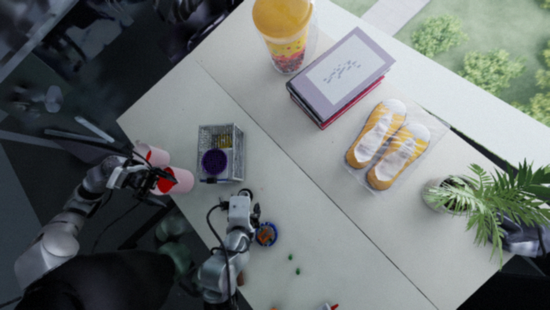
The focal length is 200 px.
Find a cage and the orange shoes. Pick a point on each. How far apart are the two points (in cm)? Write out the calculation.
Cage: at (225, 158), depth ≈ 59.5 cm
Orange shoes: at (376, 157), depth ≈ 53.9 cm
Offset across the image ≈ 41.7 cm
Depth offset = 59.5 − 53.9 = 5.6 cm
Straight-line distance = √(offset across the image² + depth offset²) = √(41.7² + 5.6²) = 42.1 cm
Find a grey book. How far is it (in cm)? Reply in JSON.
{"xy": [291, 90], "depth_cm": 63.7}
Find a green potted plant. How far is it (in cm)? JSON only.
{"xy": [445, 193], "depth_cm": 33.5}
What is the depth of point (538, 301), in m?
0.762
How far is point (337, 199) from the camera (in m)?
0.621
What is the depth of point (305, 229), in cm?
62.0
